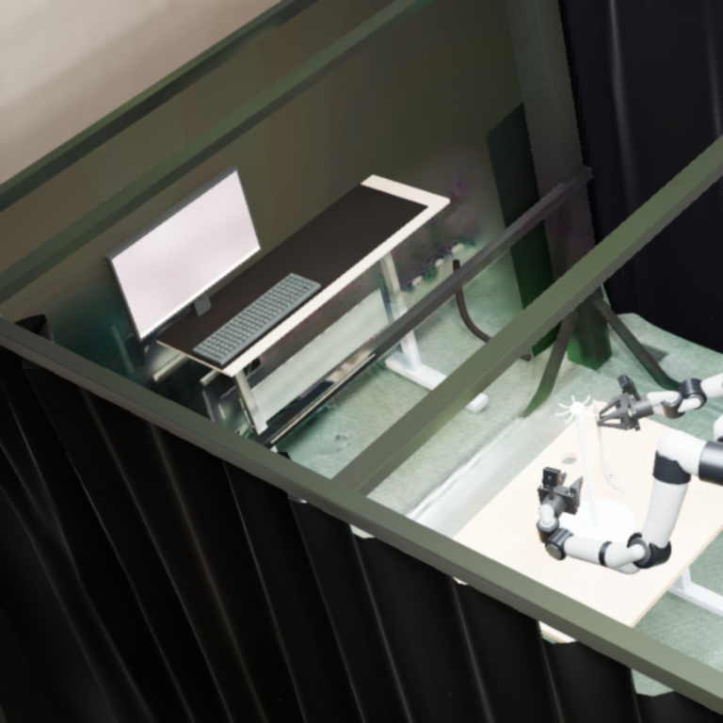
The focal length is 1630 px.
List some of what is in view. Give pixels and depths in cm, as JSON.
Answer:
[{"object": "keyboard", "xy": [271, 303], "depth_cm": 530.7}, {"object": "white utensil stand", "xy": [610, 522], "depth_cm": 441.8}]

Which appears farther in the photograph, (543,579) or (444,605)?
(543,579)

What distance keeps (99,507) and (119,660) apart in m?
0.82

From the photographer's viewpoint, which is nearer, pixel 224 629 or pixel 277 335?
pixel 224 629

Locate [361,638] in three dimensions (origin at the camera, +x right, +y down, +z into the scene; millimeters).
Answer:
(-1, 508, 2990)

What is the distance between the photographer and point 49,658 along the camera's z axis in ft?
15.33

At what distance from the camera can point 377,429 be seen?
19.325 feet

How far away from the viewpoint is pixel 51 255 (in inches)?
139.75

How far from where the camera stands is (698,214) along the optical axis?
5.26 m

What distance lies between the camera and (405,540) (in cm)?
261.6

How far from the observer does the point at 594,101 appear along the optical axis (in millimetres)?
5334

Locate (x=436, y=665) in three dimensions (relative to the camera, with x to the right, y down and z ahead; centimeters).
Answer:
(13.1, 53.2, 285.9)

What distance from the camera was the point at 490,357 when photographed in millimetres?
2944

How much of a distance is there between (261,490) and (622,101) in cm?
267.3

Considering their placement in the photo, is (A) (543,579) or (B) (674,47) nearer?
(A) (543,579)

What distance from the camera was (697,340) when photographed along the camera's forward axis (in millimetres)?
5620

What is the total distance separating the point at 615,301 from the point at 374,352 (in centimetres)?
126.3

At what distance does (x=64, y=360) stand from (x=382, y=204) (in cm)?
260.3
